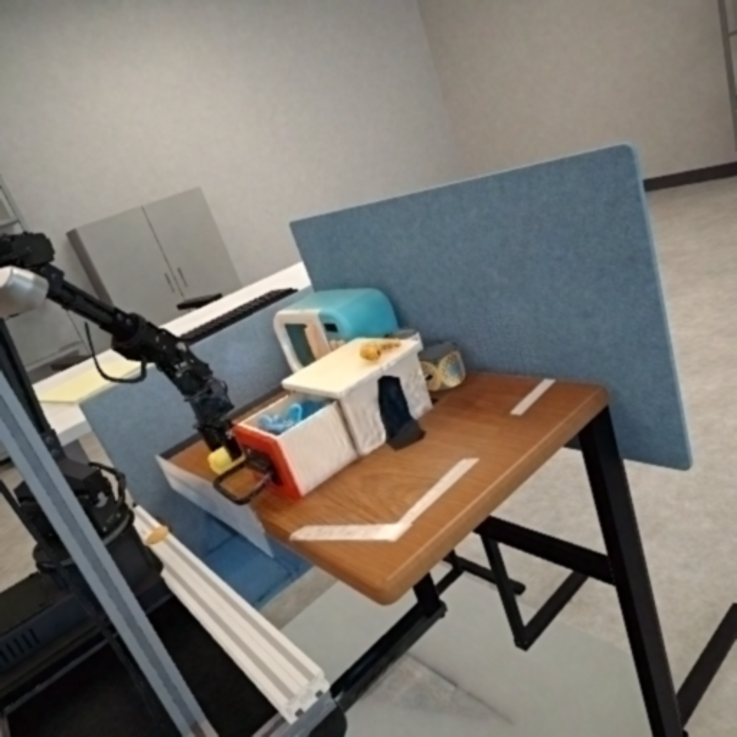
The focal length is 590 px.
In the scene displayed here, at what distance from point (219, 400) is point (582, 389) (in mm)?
488

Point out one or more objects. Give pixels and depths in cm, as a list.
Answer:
- chicken wing toy [367, 350]: 77.0 cm
- white drawer cabinet [392, 413]: 78.9 cm

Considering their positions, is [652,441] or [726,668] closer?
[652,441]

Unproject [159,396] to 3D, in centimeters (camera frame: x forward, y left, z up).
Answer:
(103.8, 36.7, -4.9)

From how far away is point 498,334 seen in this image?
32.87 inches

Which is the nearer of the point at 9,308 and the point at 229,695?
the point at 9,308

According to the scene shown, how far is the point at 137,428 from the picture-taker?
100.8cm

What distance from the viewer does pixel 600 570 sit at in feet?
2.788

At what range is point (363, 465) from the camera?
2.452 feet

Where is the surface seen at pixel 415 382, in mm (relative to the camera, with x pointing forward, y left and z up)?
(809, -64, -19)

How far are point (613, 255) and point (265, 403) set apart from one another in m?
0.667

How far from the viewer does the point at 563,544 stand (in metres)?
0.901

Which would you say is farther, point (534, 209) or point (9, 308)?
point (534, 209)

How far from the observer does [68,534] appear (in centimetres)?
37.6

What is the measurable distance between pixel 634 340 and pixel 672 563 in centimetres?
84.2

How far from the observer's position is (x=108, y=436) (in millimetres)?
980

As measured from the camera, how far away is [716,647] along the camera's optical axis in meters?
1.061

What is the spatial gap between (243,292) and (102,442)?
3.798 ft
